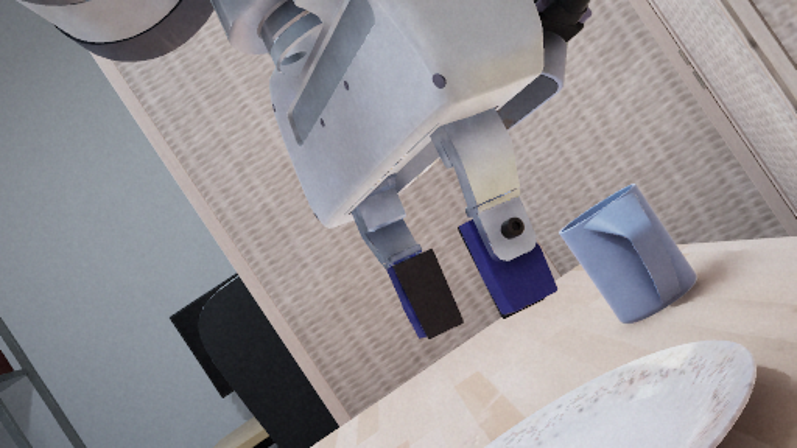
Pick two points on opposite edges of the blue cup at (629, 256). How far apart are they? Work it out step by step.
Physical size ~ 7.6 cm
Endpoints: (593, 281), (667, 231)
Size in pixels = sqrt((667 - 593)**2 + (281 - 231)**2) = 89 px
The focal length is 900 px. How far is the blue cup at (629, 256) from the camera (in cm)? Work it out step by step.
Distance = focal length * physical size / size in pixels = 900 * 7.6 / 89 = 76.9 cm
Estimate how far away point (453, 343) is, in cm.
137.5
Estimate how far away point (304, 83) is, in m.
0.379
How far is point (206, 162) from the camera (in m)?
1.372
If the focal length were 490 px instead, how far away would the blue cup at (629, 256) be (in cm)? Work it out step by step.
Distance = focal length * physical size / size in pixels = 490 * 7.6 / 89 = 41.8 cm
